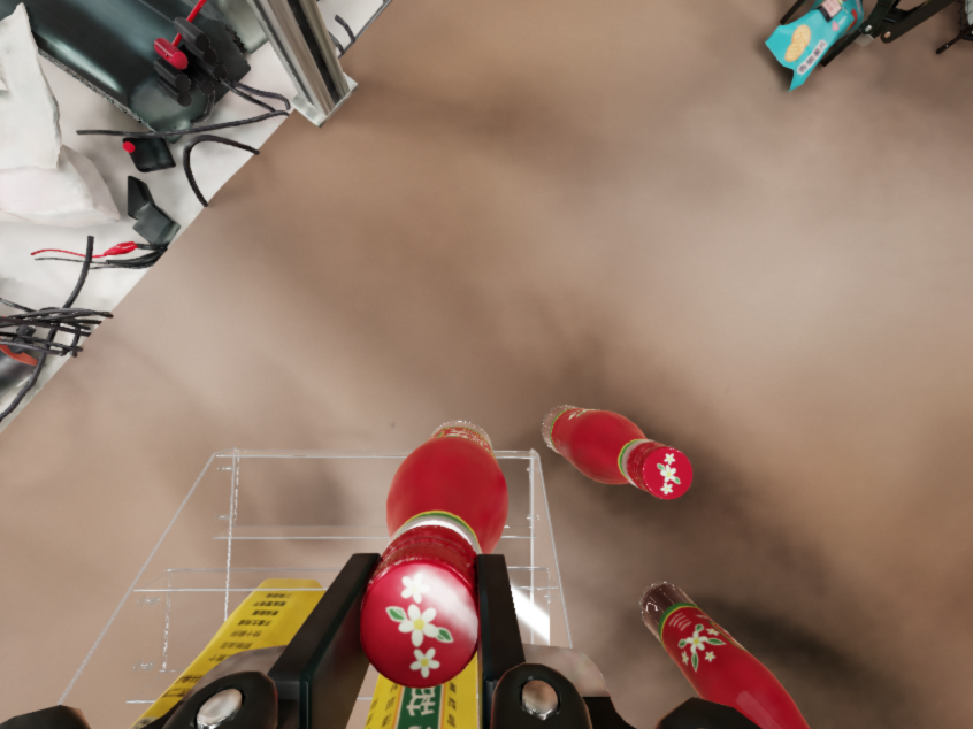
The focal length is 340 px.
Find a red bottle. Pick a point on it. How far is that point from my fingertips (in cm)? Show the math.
Where the fingertips would meet: pixel (428, 595), depth ≈ 8.7 cm
Red bottle: pixel (705, 664), depth ≈ 25.9 cm
Ahead = object depth − fingertip depth = 25.9 − 8.7 = 17.2 cm
Right of the fingertips ≈ 18.5 cm
Down from the fingertips ≈ 16.7 cm
Total distance = √(ahead² + right² + down²) = √(17.2² + 18.5² + 16.7²) = 30.3 cm
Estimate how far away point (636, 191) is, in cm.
38.0
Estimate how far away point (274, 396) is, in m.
0.35
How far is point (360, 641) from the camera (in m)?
0.07
